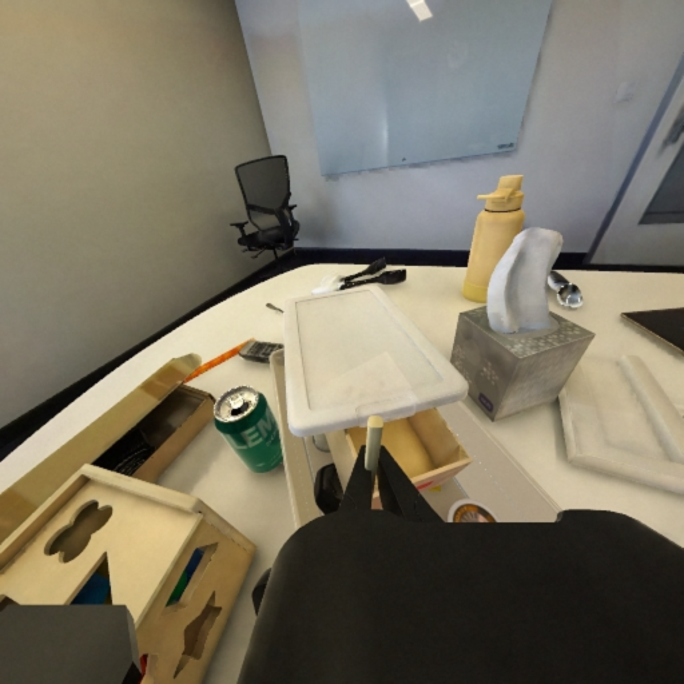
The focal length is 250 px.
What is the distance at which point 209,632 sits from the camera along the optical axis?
0.217 m

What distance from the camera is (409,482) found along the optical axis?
10.3 cm

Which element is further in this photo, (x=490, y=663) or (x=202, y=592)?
(x=202, y=592)

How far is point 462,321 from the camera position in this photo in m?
0.369

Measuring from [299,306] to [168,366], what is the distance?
236 millimetres

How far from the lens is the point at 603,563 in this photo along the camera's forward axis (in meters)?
0.022

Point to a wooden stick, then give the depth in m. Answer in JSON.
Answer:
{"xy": [372, 426], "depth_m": 0.093}

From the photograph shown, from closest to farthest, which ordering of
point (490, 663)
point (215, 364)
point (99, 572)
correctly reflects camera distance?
point (490, 663) < point (99, 572) < point (215, 364)

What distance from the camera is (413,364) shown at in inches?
12.21

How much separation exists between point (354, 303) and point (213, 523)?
36.9cm

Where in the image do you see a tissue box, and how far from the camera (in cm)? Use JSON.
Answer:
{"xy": [509, 369], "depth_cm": 30.5}

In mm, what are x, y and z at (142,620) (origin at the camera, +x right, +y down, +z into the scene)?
(-130, 181, 159)

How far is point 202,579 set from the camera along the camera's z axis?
20.6 centimetres

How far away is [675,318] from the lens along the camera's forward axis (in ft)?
1.532

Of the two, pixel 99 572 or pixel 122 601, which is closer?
pixel 122 601

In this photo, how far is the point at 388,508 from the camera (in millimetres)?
107

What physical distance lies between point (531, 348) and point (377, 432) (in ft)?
0.970

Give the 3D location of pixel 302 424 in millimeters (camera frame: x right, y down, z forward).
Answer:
(-39, 82, 245)

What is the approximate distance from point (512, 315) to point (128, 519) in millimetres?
453

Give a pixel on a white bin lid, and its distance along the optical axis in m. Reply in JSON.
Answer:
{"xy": [356, 357], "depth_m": 0.332}

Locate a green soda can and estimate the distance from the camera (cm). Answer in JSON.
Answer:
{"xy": [235, 424], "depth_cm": 28.1}
